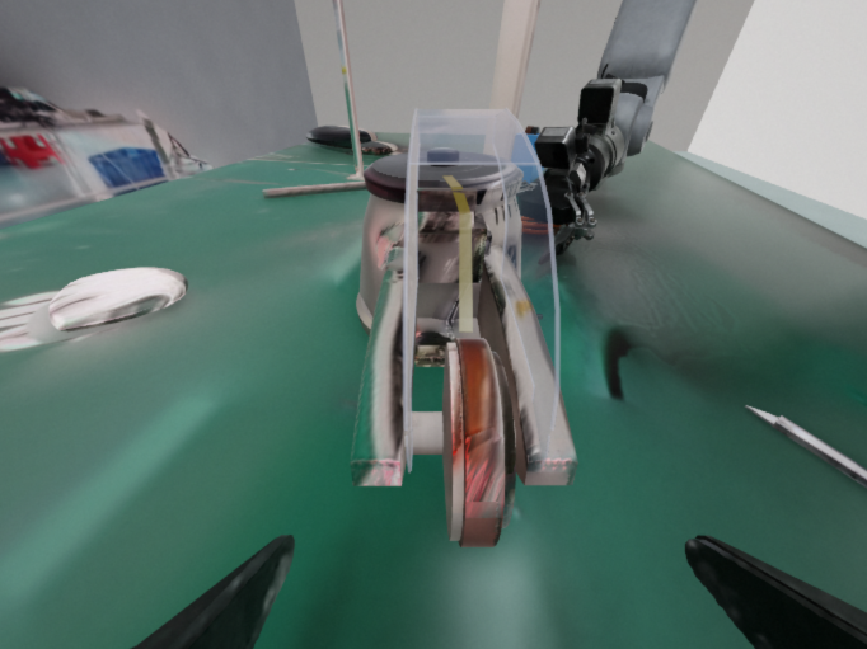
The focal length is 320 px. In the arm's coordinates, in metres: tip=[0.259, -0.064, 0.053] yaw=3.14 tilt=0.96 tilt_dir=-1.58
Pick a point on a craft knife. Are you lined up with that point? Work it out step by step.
Craft knife: pixel (828, 452)
Where the gripper would land if lowered vertically: (460, 615)
Offset right in the picture ≈ 0.240 m
Offset up in the picture ≈ 0.078 m
Picture right, in the arm's axes = (cos(yaw), sin(yaw)) = (cos(3.14), sin(3.14)) = (-1.000, 0.002)
Picture up, in the arm's axes = (-sin(yaw), cos(yaw)) = (-0.002, -1.000)
Move = offset right × picture right + offset up × picture up = 0.240 × (-1.000, 0.002) + 0.078 × (-0.002, -1.000) = (-0.240, -0.078) m
New position = tip + move = (0.259, -0.064) + (-0.240, -0.078) = (0.019, -0.142) m
Distance to move = √((-0.240)² + (-0.078)²) = 0.252 m
Lined up (within 0.02 m)? 0.252 ≥ 0.02, so no
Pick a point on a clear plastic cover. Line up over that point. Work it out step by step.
Clear plastic cover: pixel (543, 323)
Where the gripper would land if lowered vertically: (460, 615)
Offset right in the picture ≈ 0.026 m
Offset up in the picture ≈ 0.059 m
Picture right, in the arm's axes = (cos(yaw), sin(yaw)) = (cos(3.14), sin(3.14)) = (-1.000, 0.002)
Picture up, in the arm's axes = (-sin(yaw), cos(yaw)) = (-0.002, -1.000)
Move = offset right × picture right + offset up × picture up = 0.026 × (-1.000, 0.002) + 0.059 × (-0.002, -1.000) = (-0.026, -0.059) m
New position = tip + move = (0.259, -0.064) + (-0.026, -0.059) = (0.233, -0.123) m
Distance to move = √((-0.026)² + (-0.059)²) = 0.064 m
Lined up before moving (within 0.02 m)? 0.064 ≥ 0.02, so no
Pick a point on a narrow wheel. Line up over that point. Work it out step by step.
Narrow wheel: pixel (482, 470)
Where the gripper would land if lowered vertically: (460, 615)
Offset right in the picture ≈ 0.002 m
Offset up in the picture ≈ 0.019 m
Picture right, in the arm's axes = (cos(yaw), sin(yaw)) = (cos(3.14), sin(3.14)) = (-1.000, 0.002)
Picture up, in the arm's axes = (-sin(yaw), cos(yaw)) = (-0.002, -1.000)
Move = offset right × picture right + offset up × picture up = 0.002 × (-1.000, 0.002) + 0.019 × (-0.002, -1.000) = (-0.002, -0.019) m
New position = tip + move = (0.259, -0.064) + (-0.002, -0.019) = (0.257, -0.083) m
Distance to move = √((-0.002)² + (-0.019)²) = 0.019 m
Lined up before moving (within 0.02 m)? 0.019 < 0.02, so yes
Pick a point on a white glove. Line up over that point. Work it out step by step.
White glove: pixel (101, 297)
Where the gripper would land if lowered vertically: (460, 615)
Offset right in the picture ≈ -0.341 m
Offset up in the picture ≈ 0.235 m
Picture right, in the arm's axes = (cos(yaw), sin(yaw)) = (cos(3.14), sin(3.14)) = (-1.000, 0.002)
Picture up, in the arm's axes = (-sin(yaw), cos(yaw)) = (-0.002, -1.000)
Move = offset right × picture right + offset up × picture up = -0.341 × (-1.000, 0.002) + 0.235 × (-0.002, -1.000) = (0.341, -0.236) m
New position = tip + move = (0.259, -0.064) + (0.341, -0.236) = (0.600, -0.300) m
Distance to move = √(0.341² + (-0.236)²) = 0.415 m
Lined up before moving (within 0.02 m)? 0.415 ≥ 0.02, so no
